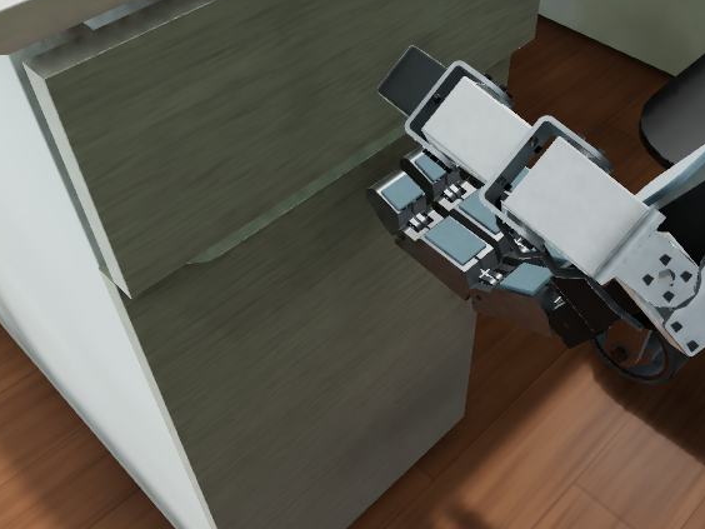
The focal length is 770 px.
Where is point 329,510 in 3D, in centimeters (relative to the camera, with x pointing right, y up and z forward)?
(-2.3, -25.2, 79.1)

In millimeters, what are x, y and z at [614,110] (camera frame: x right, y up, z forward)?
(478, 280, 1385)

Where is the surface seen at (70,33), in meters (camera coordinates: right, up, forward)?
(-0.122, 0.100, 0.342)

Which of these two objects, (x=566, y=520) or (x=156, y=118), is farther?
(x=566, y=520)

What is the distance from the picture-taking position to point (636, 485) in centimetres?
90.6

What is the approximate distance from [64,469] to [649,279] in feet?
2.836

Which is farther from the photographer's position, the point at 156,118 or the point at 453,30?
the point at 453,30

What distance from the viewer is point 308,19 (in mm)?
377

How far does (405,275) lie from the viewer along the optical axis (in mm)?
631

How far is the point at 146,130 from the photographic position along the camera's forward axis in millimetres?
345

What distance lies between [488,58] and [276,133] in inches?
7.13

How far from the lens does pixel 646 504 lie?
2.919ft

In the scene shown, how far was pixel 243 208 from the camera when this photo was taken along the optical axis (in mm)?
418

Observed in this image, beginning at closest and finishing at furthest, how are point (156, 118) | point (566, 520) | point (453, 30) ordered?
point (156, 118) < point (453, 30) < point (566, 520)

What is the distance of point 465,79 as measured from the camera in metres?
0.296

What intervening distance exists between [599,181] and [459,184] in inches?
8.13

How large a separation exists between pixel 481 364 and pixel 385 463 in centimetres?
25.4

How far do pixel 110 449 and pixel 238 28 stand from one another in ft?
2.372

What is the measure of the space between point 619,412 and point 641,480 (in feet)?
0.312

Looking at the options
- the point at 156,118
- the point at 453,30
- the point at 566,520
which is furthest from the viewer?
the point at 566,520

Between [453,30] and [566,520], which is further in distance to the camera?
[566,520]

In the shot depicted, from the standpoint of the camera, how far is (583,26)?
1543mm

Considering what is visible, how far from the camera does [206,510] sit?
61.9 cm
